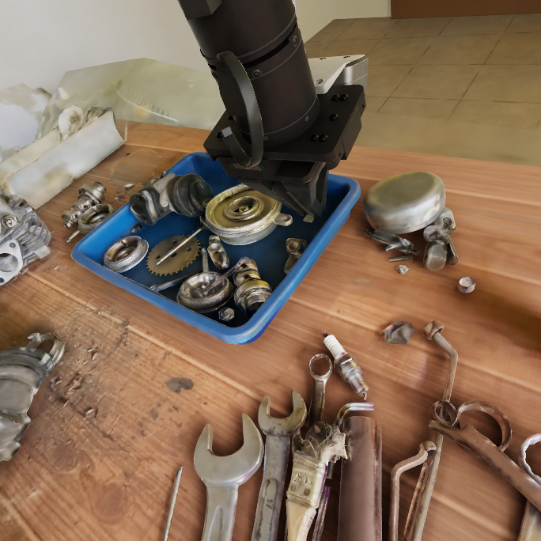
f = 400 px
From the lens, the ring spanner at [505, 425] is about 22.2 cm away.
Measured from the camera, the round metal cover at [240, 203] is 39.9 cm away.
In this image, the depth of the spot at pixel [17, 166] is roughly 59.8 cm.
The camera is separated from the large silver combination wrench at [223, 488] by 23.3 cm.
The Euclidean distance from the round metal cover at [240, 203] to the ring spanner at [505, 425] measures 28.5 cm.
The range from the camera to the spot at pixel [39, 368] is 32.3 cm.
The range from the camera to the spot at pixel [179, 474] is 25.1 cm.
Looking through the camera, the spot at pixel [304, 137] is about 25.8 cm away.
